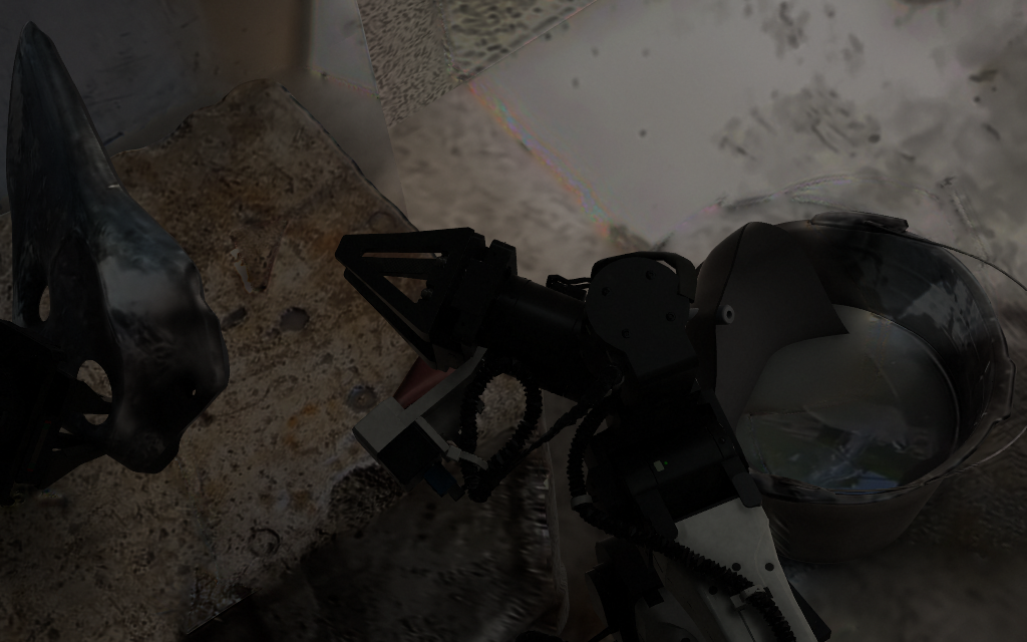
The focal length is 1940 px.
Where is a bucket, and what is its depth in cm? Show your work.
Position in the image: (864, 434)
Edge pixels: (856, 559), (917, 234)
Size in the image = √((917 - 856)² + (559 - 234)²) = 331 px
Physical size ≈ 30.0 cm
Distance = focal length · physical size / size in the image = 1940 · 30.0 / 331 = 175.8 cm
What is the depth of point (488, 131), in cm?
211.4
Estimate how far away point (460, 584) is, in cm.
157.5
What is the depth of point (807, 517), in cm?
168.3
